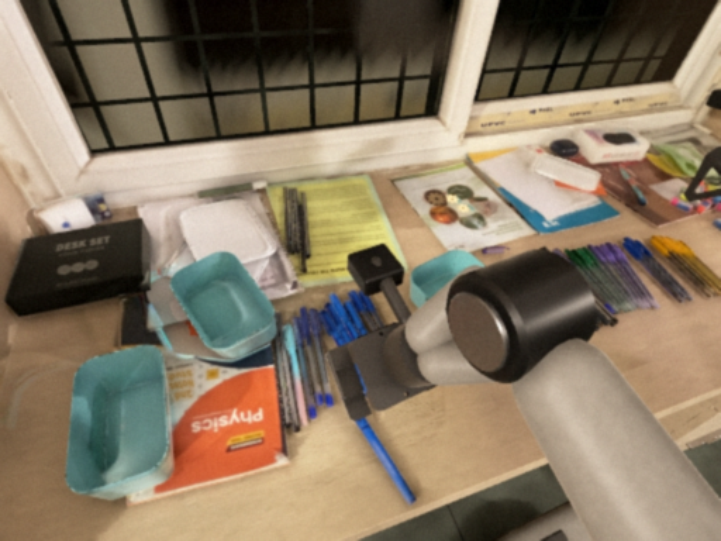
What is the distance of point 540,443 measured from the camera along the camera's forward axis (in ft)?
0.708

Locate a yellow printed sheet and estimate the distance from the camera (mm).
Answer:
[352,209], 787 mm

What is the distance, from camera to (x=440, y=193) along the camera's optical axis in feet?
2.742

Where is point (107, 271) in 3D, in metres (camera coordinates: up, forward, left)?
(-0.001, 0.592, 0.359)

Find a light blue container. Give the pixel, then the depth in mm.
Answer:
(251, 319), 582 mm

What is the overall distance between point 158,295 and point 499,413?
499 millimetres

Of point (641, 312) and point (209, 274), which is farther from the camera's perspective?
point (641, 312)

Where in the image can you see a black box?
[114,272]

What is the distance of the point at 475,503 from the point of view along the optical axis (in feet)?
3.709

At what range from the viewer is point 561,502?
114.5cm

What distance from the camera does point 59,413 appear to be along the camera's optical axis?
0.494 meters

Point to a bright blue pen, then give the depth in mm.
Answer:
(392, 467), 463 mm

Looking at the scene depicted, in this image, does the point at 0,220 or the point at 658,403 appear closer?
the point at 658,403

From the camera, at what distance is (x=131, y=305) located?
0.601 m

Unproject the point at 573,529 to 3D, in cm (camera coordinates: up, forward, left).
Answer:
(-56.9, 91.9, -47.0)

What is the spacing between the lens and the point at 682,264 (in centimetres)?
72.8

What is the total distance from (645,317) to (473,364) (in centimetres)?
55.9

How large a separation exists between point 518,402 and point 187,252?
586mm

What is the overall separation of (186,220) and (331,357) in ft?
1.541

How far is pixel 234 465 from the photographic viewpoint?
46.0 centimetres

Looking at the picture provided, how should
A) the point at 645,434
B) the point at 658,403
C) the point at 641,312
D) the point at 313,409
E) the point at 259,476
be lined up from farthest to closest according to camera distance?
1. the point at 641,312
2. the point at 658,403
3. the point at 313,409
4. the point at 259,476
5. the point at 645,434
